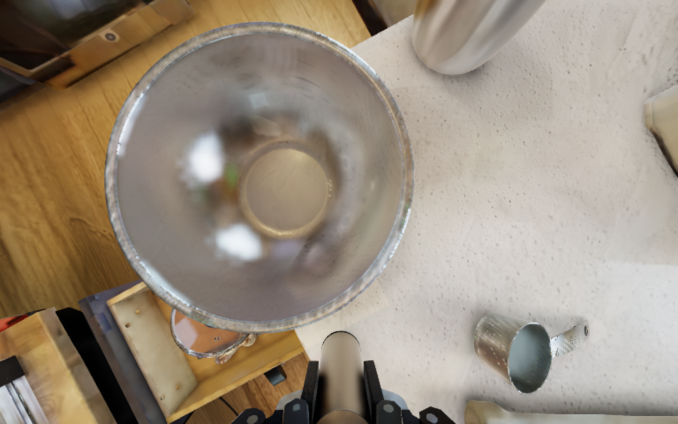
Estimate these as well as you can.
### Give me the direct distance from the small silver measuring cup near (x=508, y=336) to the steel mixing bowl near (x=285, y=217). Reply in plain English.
The straight-line distance between the small silver measuring cup near (x=508, y=336) and the steel mixing bowl near (x=285, y=217) is 21 centimetres.

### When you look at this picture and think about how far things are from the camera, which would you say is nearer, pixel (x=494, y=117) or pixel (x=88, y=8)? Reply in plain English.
From the camera's viewpoint, the closer of pixel (x=494, y=117) and pixel (x=88, y=8) is pixel (x=494, y=117).

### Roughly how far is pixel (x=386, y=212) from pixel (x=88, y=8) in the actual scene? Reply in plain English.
From pixel (x=386, y=212) to pixel (x=88, y=8) it is 146 centimetres.

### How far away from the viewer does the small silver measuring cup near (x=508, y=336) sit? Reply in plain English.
From where the picture was taken, the small silver measuring cup near (x=508, y=336) is about 18 centimetres away.

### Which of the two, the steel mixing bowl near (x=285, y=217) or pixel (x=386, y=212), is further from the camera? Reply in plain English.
Of the steel mixing bowl near (x=285, y=217) and pixel (x=386, y=212), the one sitting further away is the steel mixing bowl near (x=285, y=217).

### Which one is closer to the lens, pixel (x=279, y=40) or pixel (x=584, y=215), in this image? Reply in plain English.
In the comparison between pixel (x=279, y=40) and pixel (x=584, y=215), the closer to the camera is pixel (x=279, y=40).

